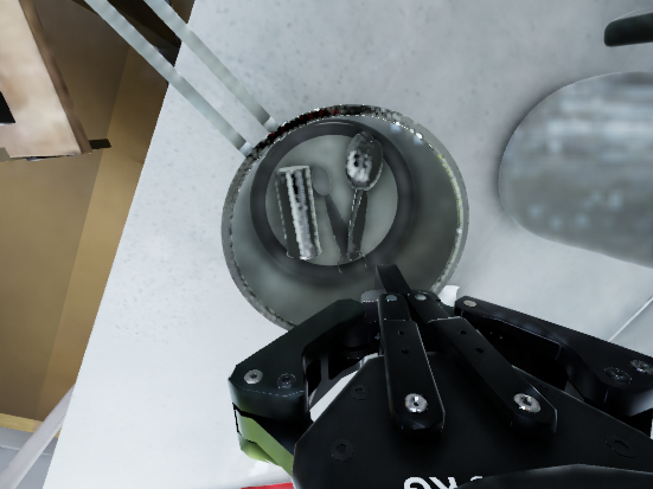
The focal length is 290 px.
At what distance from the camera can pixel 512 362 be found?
11.1cm

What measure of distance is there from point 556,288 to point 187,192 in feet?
1.478

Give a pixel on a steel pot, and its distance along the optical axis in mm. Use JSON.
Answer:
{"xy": [403, 219], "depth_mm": 303}

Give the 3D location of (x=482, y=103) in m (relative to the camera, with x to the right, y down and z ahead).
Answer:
(0.149, -0.134, 0.278)

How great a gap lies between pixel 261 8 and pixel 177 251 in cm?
23.0

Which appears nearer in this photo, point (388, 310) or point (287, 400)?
point (287, 400)

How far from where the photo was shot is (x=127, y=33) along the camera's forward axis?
5.66 inches

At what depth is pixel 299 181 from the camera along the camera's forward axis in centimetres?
24.8

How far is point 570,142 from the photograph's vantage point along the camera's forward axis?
8.96 inches

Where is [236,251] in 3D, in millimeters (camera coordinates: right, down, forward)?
(-64, 5, 206)

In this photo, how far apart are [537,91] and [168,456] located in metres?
0.632

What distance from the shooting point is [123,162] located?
109.0 centimetres

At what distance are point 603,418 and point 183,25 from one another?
220 millimetres

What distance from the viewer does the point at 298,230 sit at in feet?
0.862

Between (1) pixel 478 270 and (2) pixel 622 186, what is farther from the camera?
(1) pixel 478 270

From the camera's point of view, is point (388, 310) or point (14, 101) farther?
point (14, 101)

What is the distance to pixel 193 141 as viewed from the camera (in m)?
0.263

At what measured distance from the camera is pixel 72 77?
976 mm
